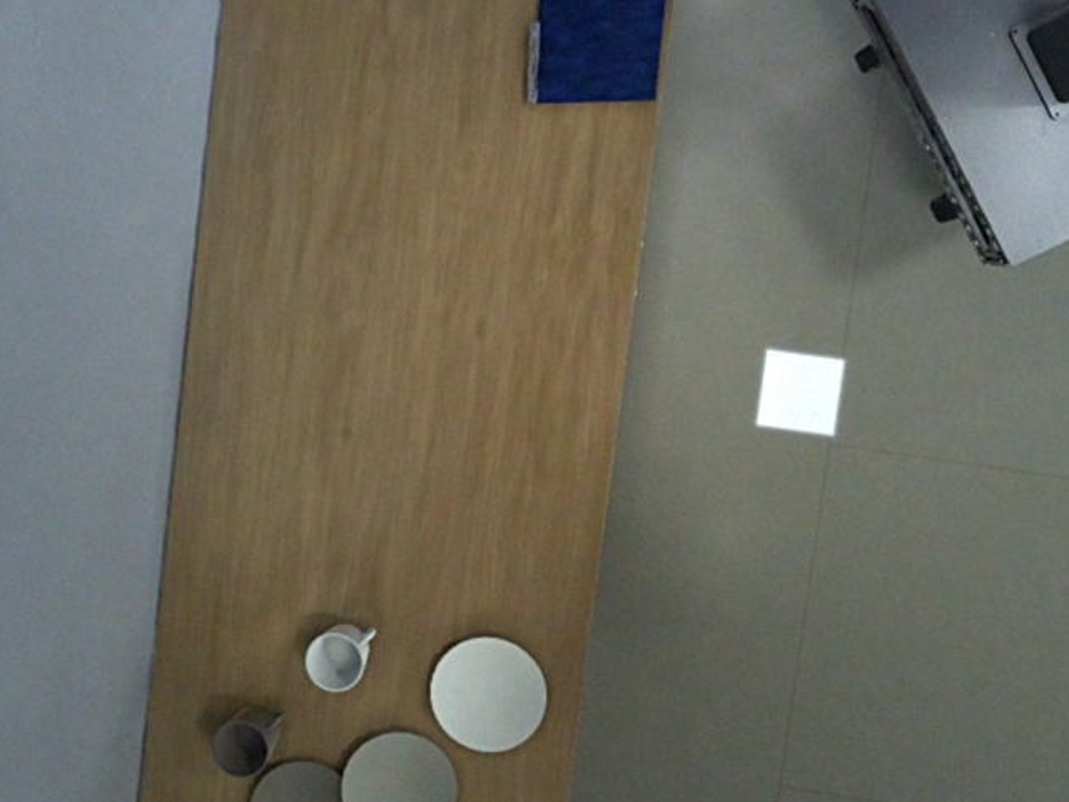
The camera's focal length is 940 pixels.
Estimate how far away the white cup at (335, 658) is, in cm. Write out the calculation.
True span ≈ 8.6 cm
Edges: (326, 689), (346, 625)
Span in the image = √((346 - 326)² + (689 - 625)²) = 67 px
Depth = focal length · true span / span in the image = 940 · 8.6 / 67 = 120.7 cm
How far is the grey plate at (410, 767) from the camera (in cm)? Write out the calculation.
True span ≈ 15.7 cm
Edges: (342, 789), (455, 789)
Span in the image = 455 - 342 = 113 px
Depth = focal length · true span / span in the image = 940 · 15.7 / 113 = 130.6 cm
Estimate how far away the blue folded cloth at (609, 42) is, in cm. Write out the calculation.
True span ≈ 17.4 cm
Edges: (529, 42), (661, 42)
Span in the image = 661 - 529 = 132 px
Depth = focal length · true span / span in the image = 940 · 17.4 / 132 = 123.9 cm
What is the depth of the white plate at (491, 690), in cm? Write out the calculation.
True span ≈ 15.8 cm
Edges: (447, 653), (529, 735)
Span in the image = √((529 - 447)² + (735 - 653)²) = 116 px
Depth = focal length · true span / span in the image = 940 · 15.8 / 116 = 128.0 cm
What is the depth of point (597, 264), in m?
1.265
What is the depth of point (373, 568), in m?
1.311
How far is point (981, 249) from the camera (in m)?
1.747
